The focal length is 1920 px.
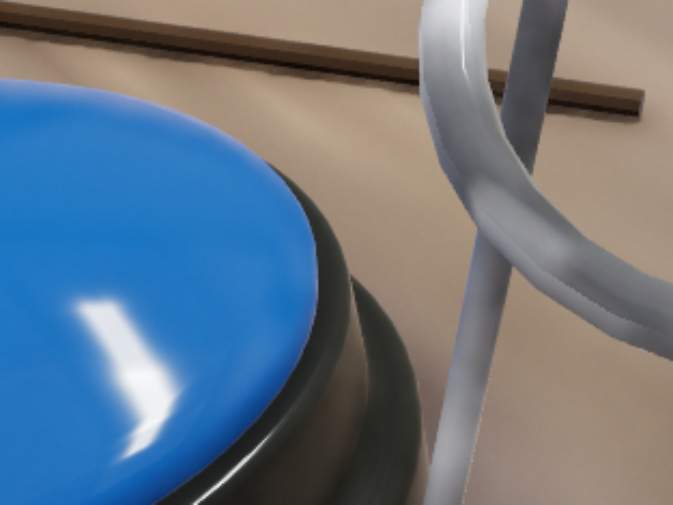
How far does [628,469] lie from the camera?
18.2cm

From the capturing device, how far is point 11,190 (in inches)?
6.01

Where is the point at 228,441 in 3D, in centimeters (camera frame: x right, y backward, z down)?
(-0.8, -14.6, 1.4)

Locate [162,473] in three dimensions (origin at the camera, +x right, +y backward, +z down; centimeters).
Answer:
(-1.3, -14.1, 1.6)

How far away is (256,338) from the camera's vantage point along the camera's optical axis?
0.15m

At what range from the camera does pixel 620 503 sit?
0.585ft

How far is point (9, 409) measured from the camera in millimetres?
139

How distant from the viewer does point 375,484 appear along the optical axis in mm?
161

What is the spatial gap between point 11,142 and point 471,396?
4.5 centimetres

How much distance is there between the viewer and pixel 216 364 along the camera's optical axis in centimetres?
14.7

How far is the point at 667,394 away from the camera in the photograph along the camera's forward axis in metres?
0.19
